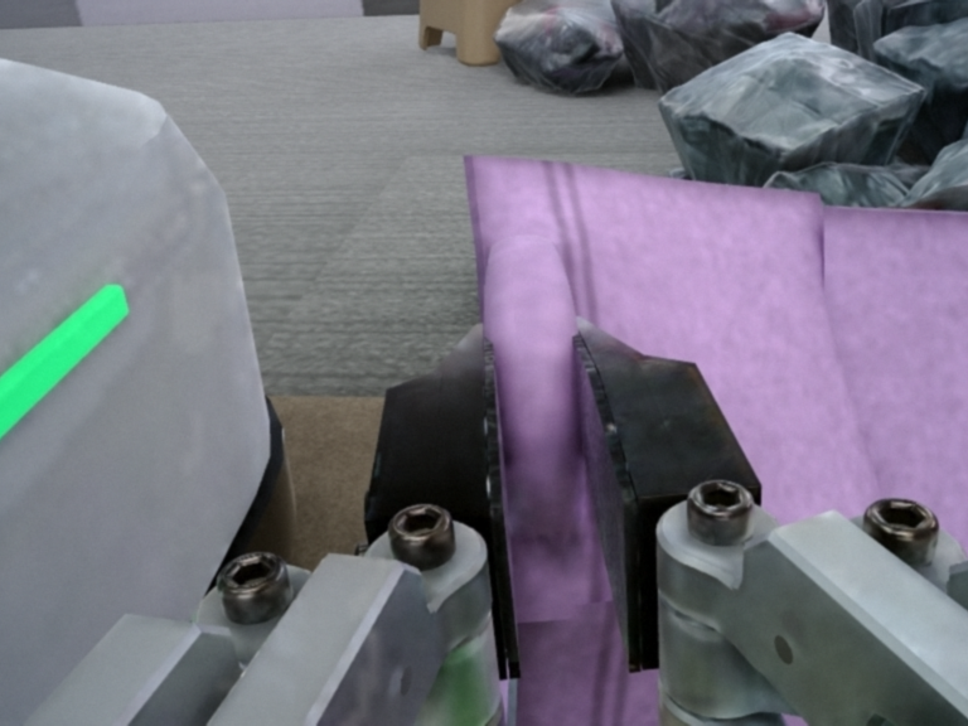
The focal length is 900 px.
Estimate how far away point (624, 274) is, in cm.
15.6
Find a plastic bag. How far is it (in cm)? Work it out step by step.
Location: (845, 93)
Edge pixels: (666, 127), (922, 85)
Size in pixels = sqrt((922 - 666)^2 + (127 - 85)^2) = 259 px
Physical size ≈ 24.9 cm
Depth = focal length * physical size / size in pixels = 900 * 24.9 / 259 = 86.5 cm
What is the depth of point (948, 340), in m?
0.173
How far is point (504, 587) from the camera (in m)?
0.084
